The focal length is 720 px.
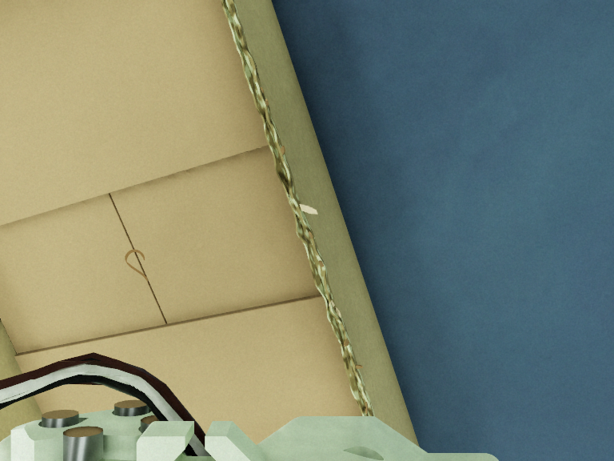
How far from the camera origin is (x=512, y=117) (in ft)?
0.69

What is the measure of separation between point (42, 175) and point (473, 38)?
0.528 ft

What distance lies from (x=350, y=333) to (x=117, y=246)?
10.2cm

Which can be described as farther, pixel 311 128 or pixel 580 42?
pixel 311 128

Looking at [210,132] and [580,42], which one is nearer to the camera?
[580,42]

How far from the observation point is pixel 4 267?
0.29m

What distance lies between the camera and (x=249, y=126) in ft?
0.76

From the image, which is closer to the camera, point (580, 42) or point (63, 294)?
point (580, 42)

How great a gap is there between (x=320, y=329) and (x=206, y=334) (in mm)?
46

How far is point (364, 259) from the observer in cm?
24.3

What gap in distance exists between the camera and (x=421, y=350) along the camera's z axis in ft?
0.81

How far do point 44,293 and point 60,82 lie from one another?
8.9 cm

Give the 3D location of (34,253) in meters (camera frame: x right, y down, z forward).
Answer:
(-0.108, 0.009, 0.284)

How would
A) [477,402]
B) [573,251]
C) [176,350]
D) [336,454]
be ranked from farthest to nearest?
[176,350] > [477,402] > [573,251] > [336,454]

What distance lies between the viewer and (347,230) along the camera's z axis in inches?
9.45

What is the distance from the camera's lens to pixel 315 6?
0.718 ft

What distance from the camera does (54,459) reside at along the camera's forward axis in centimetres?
8.8

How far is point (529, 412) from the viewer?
0.795 ft

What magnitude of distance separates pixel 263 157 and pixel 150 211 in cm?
5.1

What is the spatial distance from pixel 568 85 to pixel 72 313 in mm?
203

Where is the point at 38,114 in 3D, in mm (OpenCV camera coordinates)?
(-96, -41, 257)

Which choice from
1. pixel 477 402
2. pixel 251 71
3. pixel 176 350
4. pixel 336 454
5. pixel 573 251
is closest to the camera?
pixel 336 454

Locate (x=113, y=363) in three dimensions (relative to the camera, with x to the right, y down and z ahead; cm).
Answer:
(-2.2, 1.5, 8.2)
